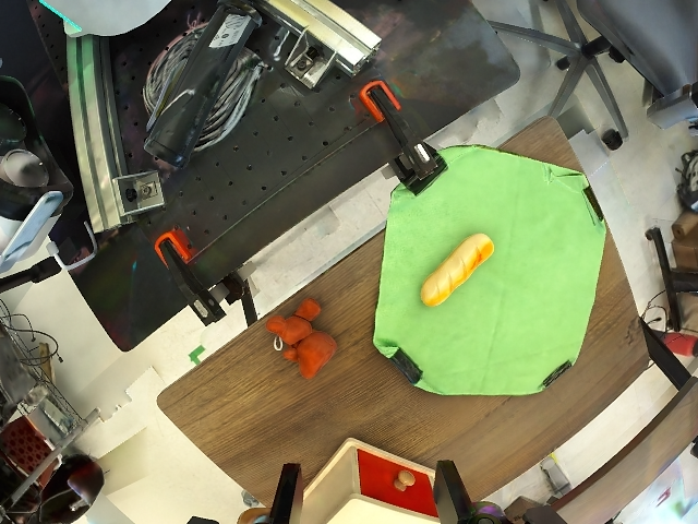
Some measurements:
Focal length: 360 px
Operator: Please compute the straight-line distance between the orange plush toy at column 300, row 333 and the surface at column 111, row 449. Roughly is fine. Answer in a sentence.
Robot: The Euclidean distance from the orange plush toy at column 300, row 333 to the surface at column 111, row 449 measures 1.53 m.
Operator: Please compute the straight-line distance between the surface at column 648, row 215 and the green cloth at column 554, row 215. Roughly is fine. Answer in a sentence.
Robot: The Euclidean distance from the surface at column 648, row 215 to the green cloth at column 554, row 215 measures 1.24 m.
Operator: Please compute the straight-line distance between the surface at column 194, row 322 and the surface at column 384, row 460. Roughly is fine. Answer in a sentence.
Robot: The Euclidean distance from the surface at column 194, row 322 to the surface at column 384, row 460 measures 0.91 m.
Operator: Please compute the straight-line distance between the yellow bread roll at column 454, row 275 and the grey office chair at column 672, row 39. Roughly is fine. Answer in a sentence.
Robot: The Euclidean distance from the yellow bread roll at column 454, row 275 to the grey office chair at column 672, row 39 measures 0.87 m.
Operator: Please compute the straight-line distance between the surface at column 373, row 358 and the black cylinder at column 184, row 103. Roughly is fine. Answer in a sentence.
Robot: The Euclidean distance from the surface at column 373, row 358 to the black cylinder at column 184, row 103 measures 0.33 m.
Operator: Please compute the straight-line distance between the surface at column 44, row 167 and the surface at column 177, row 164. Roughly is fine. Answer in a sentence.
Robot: The Euclidean distance from the surface at column 44, row 167 to the surface at column 177, row 164 measures 0.14 m.
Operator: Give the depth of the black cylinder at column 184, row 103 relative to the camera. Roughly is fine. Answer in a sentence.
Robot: The distance from the camera to the black cylinder at column 184, row 103 comes out to 0.28 m.
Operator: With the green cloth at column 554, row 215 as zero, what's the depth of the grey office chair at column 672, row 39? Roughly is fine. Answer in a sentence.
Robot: The grey office chair at column 672, row 39 is more remote from the camera than the green cloth at column 554, row 215 by 0.11 m.
